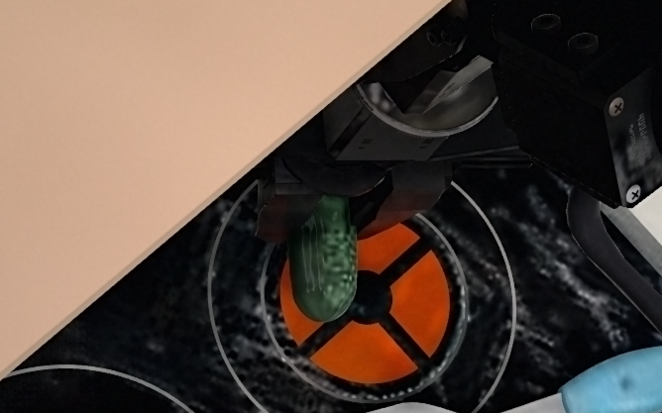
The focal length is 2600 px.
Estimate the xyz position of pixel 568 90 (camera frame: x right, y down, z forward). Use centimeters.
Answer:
(4.6, -2.2, 50.1)

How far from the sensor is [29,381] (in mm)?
712

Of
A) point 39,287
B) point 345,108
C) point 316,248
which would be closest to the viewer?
point 39,287

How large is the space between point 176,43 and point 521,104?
0.237 meters

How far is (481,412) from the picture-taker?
0.744m

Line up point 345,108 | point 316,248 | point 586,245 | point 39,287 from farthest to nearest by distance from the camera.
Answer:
1. point 316,248
2. point 345,108
3. point 586,245
4. point 39,287

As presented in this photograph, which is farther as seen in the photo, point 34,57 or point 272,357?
point 272,357

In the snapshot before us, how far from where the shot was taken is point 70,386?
0.715m

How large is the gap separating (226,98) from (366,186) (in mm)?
378

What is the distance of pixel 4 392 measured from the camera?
0.709 metres

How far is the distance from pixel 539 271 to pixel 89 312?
0.440ft

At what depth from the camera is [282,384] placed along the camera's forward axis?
28.77 inches

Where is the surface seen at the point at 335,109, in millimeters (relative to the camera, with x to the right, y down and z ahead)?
(1, -24, 647)

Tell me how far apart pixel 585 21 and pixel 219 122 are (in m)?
0.231

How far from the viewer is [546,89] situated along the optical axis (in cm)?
50.7

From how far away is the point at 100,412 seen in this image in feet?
2.345

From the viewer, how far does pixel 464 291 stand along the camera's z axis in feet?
2.469

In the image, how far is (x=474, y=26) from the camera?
1.822 ft

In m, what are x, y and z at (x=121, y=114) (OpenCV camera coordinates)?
(-0.023, -0.010, 0.284)

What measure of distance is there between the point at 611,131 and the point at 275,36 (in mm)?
215

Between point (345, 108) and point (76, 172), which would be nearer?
point (76, 172)

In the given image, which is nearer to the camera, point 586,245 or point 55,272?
point 55,272

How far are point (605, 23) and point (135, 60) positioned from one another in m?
0.233
